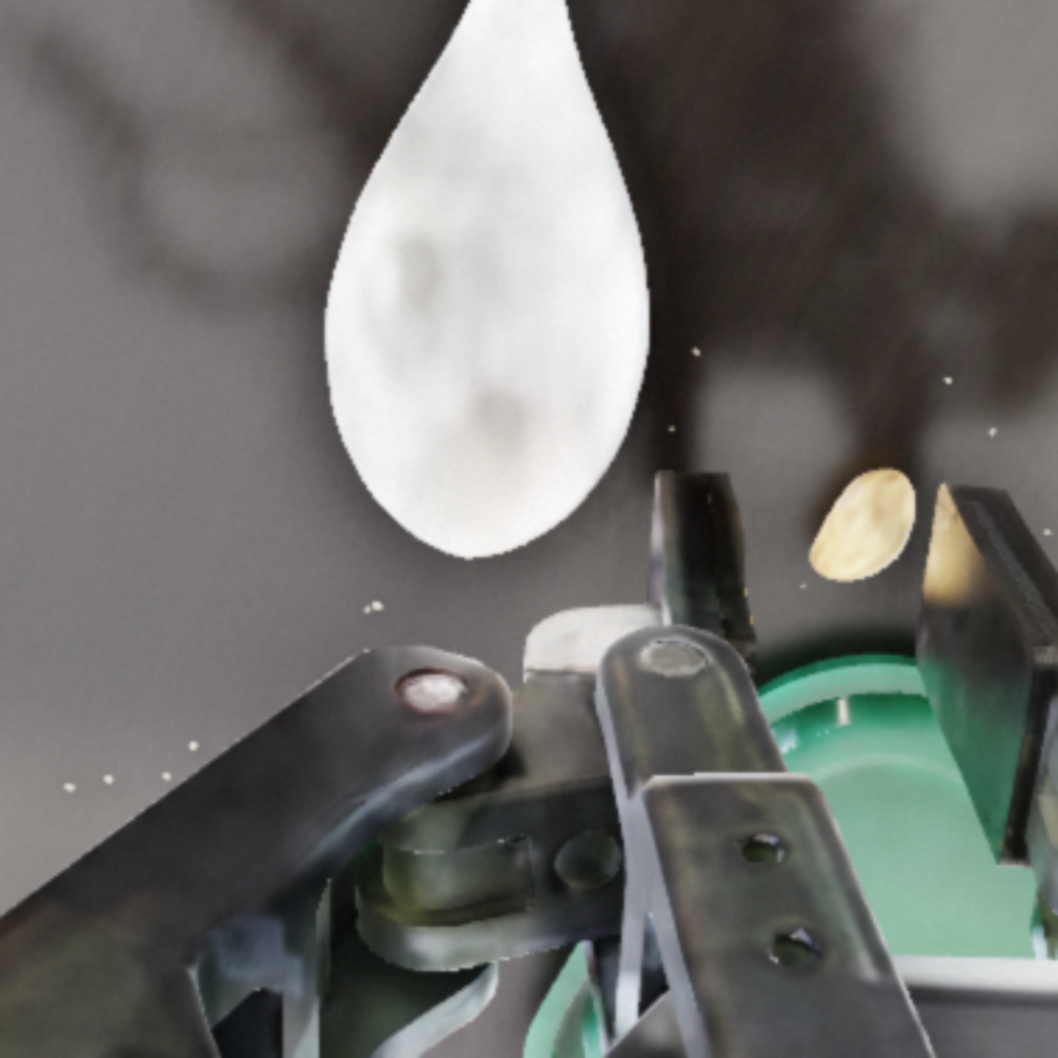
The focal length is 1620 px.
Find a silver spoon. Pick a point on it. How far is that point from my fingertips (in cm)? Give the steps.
Where the fingertips would meet: at (822, 564), depth ~ 17.2 cm
Silver spoon: at (432, 298), depth ~ 17.6 cm
Forward = object depth - fingertip depth = 17.6 - 17.2 = 0.4 cm
Right of the fingertips ~ -4.2 cm
Down from the fingertips ~ -2.9 cm
Distance = sqrt(forward**2 + right**2 + down**2) = sqrt(0.4**2 + (-4.2)**2 + (-2.9)**2) = 5.1 cm
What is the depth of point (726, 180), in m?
0.176
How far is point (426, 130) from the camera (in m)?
0.170
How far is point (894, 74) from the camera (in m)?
0.172
